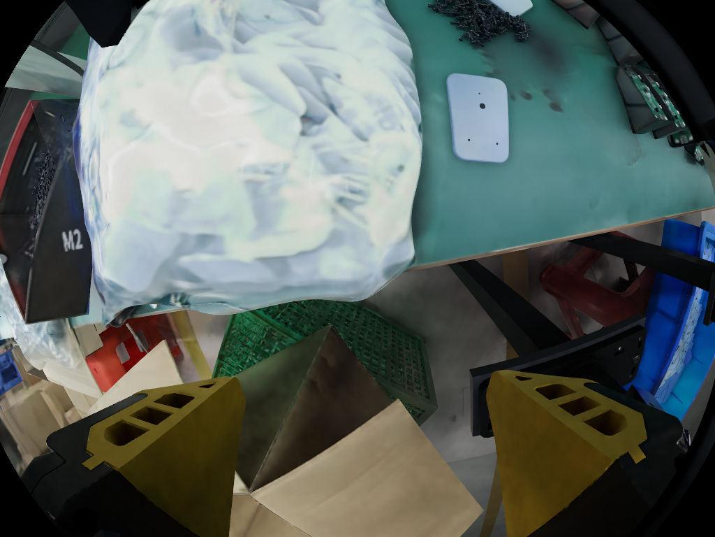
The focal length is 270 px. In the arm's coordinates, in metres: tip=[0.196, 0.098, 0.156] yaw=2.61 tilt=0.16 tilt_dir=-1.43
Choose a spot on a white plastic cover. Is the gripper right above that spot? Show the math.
White plastic cover: at (480, 97)
Where the gripper would land: (379, 290)
Gap right in the picture ~ 0.080 m
Gap up in the picture ~ 0.144 m
Picture right, in the arm's axes = (cos(yaw), sin(yaw)) = (cos(2.61), sin(2.61)) = (-0.862, 0.507)
Picture up, in the arm's axes = (-sin(yaw), cos(yaw)) = (-0.507, -0.862)
Move = gap right * picture right + gap up * picture up = 0.080 * (-0.862, 0.507) + 0.144 * (-0.507, -0.862) = (-0.142, -0.084) m
Goal = tip + move = (0.196, 0.098) + (-0.142, -0.084) = (0.054, 0.014) m
Distance to move = sqrt((-0.142)**2 + (-0.084)**2) = 0.165 m
Lined up (within 0.02 m)? 0.165 >= 0.02, so no
